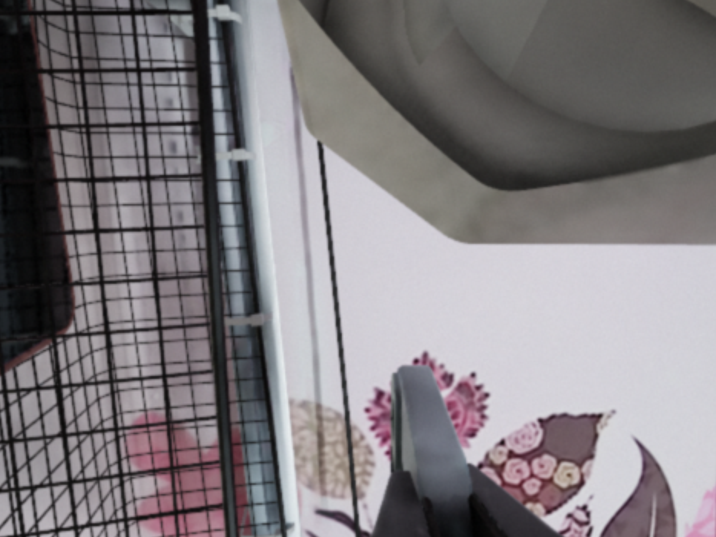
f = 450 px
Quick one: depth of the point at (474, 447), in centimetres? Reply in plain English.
The camera sees the point at (474, 447) at a depth of 33 cm.

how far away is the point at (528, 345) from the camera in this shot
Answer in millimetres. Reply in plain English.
The point at (528, 345) is at a depth of 320 mm.

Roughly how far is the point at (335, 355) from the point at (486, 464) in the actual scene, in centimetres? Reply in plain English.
A straight line from the point at (335, 355) to the point at (486, 464) would be 14 cm long.

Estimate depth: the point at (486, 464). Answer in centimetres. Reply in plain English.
The point at (486, 464) lies at roughly 33 cm from the camera.

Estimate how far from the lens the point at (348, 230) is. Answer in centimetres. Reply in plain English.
Along the camera's viewing axis, the point at (348, 230) is 30 cm out.

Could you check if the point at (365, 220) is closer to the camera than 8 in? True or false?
False

